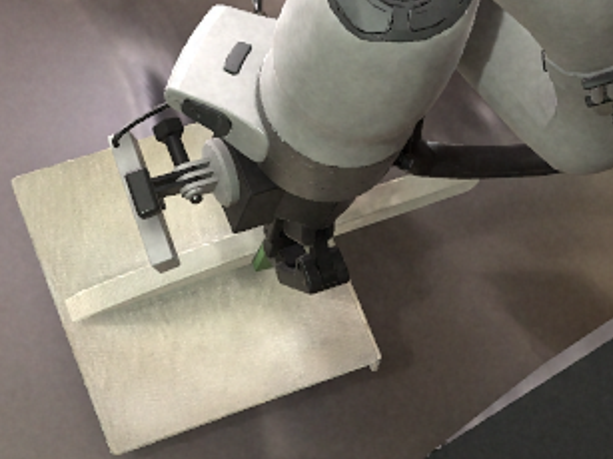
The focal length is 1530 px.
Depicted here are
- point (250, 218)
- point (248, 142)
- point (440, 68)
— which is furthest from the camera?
point (250, 218)

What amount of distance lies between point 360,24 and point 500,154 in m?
0.239

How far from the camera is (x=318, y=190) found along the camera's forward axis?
829 mm

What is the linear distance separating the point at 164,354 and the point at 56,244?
0.103m

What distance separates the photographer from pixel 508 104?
2.545 ft

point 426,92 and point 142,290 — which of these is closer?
point 426,92

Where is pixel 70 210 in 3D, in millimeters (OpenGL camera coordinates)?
(-157, 13, -1023)

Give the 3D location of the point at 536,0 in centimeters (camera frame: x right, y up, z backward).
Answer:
(9.1, 9.0, -60.4)

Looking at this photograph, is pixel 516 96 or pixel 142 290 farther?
pixel 142 290

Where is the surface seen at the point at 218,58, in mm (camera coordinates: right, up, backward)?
(-48, 93, -832)

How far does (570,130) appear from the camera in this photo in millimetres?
747

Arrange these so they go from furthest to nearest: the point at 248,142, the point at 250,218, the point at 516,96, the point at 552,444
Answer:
1. the point at 552,444
2. the point at 250,218
3. the point at 248,142
4. the point at 516,96

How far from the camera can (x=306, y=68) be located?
0.733 m

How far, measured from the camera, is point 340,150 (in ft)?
2.585

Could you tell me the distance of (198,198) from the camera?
0.857 m

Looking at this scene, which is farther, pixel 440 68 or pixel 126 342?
pixel 126 342

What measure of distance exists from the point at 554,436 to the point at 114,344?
0.287 m

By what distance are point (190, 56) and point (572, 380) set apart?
30.5cm

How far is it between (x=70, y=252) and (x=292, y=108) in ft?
0.950

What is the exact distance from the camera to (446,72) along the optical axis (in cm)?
73.3

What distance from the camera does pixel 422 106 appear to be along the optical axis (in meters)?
0.751

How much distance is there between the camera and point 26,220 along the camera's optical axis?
3.333ft
